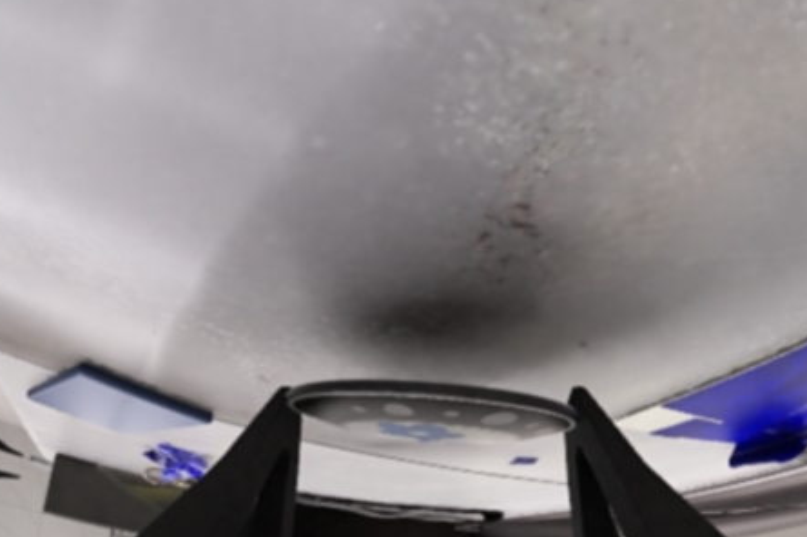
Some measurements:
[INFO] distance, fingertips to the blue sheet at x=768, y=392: 15.0cm
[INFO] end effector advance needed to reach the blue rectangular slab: 3.1cm
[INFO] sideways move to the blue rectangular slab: Left: 15.6cm
